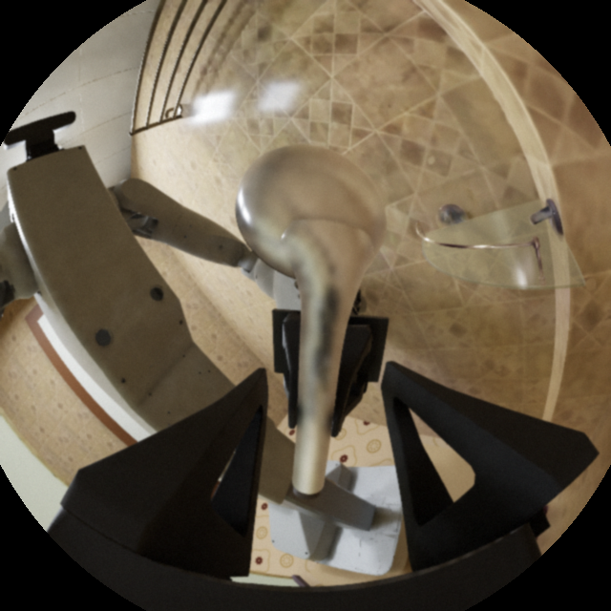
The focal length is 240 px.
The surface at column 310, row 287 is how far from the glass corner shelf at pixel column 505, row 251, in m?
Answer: 0.29 m
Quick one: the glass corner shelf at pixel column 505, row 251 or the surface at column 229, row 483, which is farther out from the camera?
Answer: The glass corner shelf at pixel column 505, row 251
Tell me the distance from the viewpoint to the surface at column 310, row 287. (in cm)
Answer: 11 cm
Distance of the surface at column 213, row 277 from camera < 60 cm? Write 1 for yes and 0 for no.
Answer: 0
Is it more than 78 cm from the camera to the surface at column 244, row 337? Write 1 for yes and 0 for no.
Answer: 1
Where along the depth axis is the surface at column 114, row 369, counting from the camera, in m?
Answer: 0.25 m
